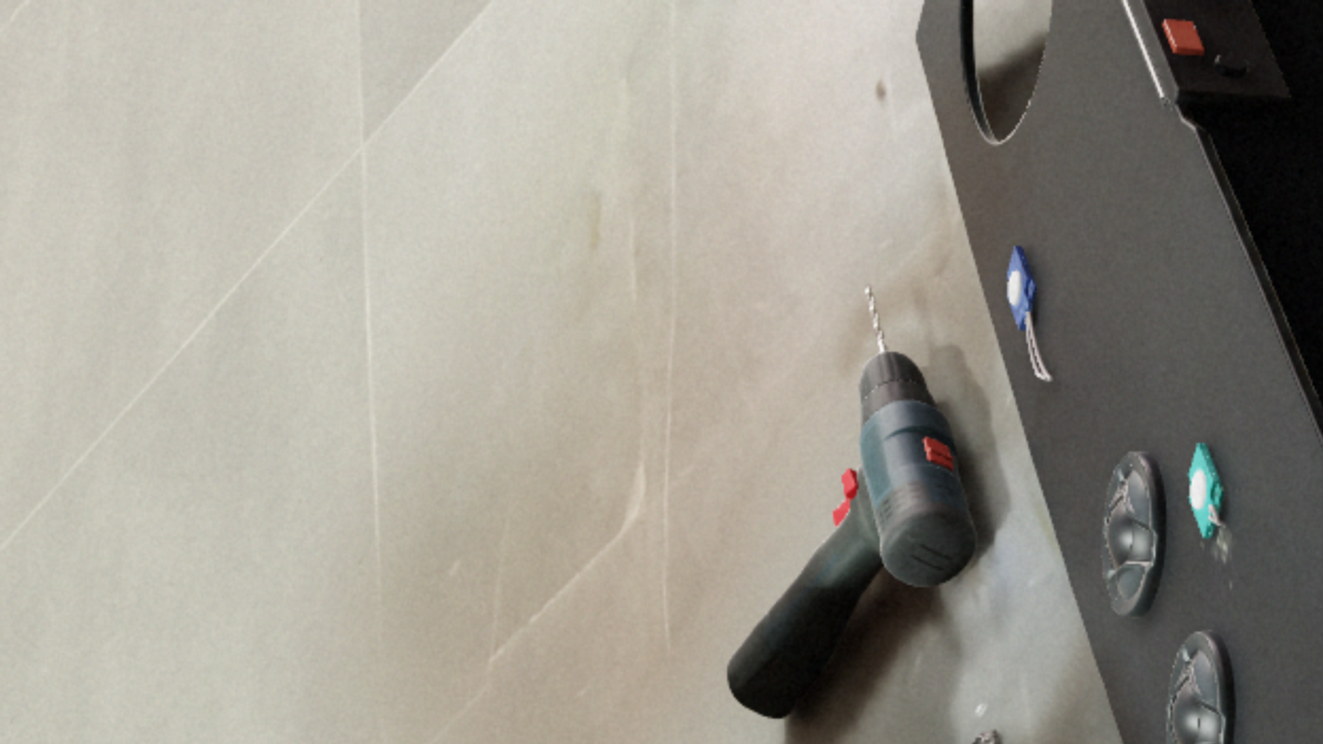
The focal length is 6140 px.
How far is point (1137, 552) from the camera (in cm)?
312.4
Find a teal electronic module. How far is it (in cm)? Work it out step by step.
Pixel: (1203, 465)
Edges: (1203, 443), (1208, 537)
Size in the image = √((1208 - 1203)² + (537 - 443)²) = 94 px
Real size ≈ 4.9 cm
Depth = focal length · real size / size in the image = 6140 · 4.9 / 94 = 320.1 cm
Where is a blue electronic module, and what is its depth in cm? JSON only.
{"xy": [1018, 270], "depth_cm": 336.4}
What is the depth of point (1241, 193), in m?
3.07
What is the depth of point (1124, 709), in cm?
315.9
